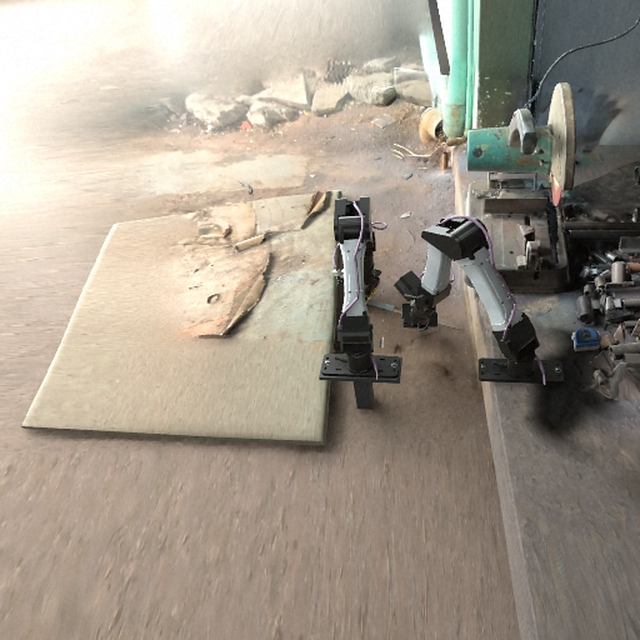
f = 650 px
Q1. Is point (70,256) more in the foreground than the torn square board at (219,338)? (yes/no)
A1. no

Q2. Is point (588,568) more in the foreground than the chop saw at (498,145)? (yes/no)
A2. yes

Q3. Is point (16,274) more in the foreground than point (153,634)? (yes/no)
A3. no

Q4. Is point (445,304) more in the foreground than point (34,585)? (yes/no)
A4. no

